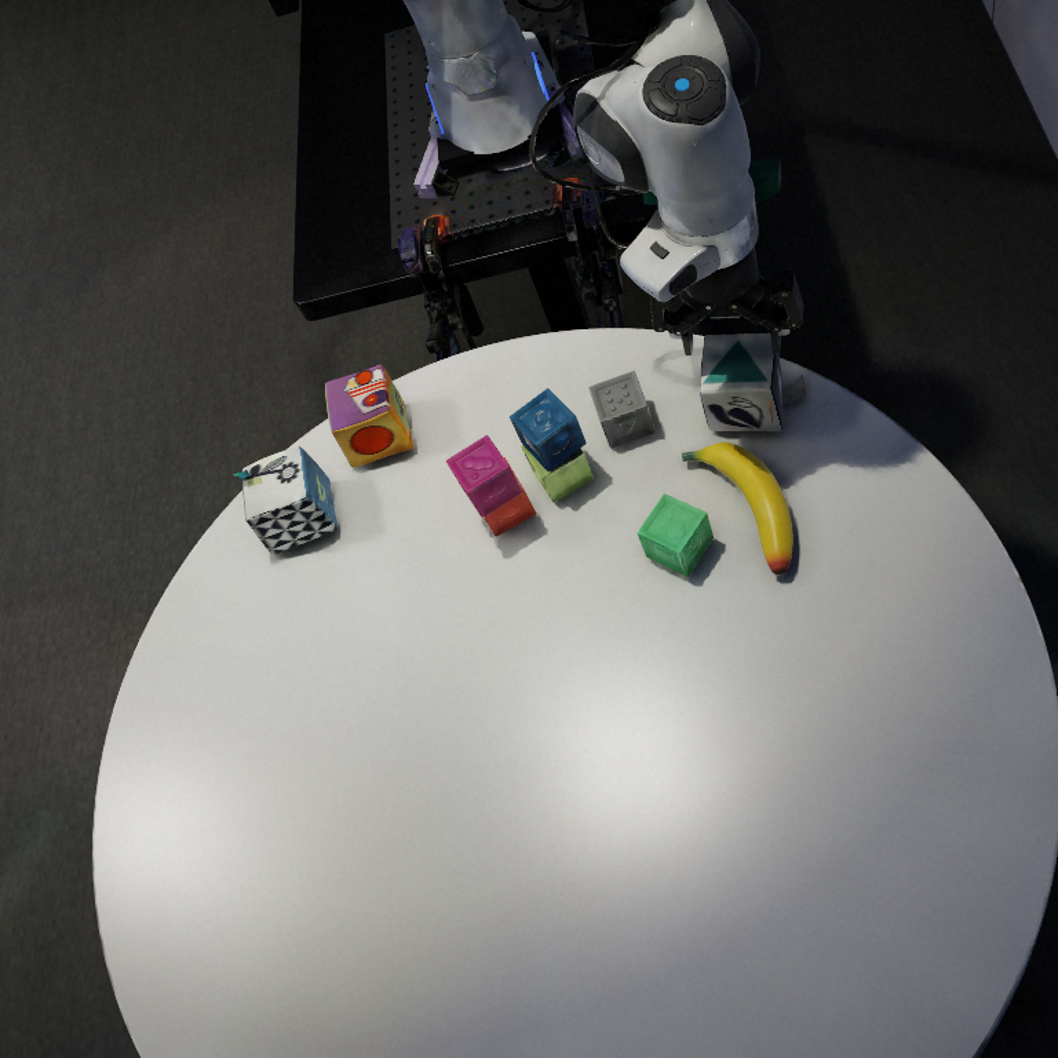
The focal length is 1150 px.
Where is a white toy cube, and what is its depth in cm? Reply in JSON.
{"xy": [752, 376], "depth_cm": 121.8}
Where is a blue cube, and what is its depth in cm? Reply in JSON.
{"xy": [555, 424], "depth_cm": 122.7}
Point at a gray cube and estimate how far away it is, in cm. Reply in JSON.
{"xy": [624, 405], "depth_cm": 128.3}
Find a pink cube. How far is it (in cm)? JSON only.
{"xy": [492, 482], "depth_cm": 122.3}
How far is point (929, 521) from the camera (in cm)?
117.2
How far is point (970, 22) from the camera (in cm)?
253.2
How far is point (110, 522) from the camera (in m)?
2.477
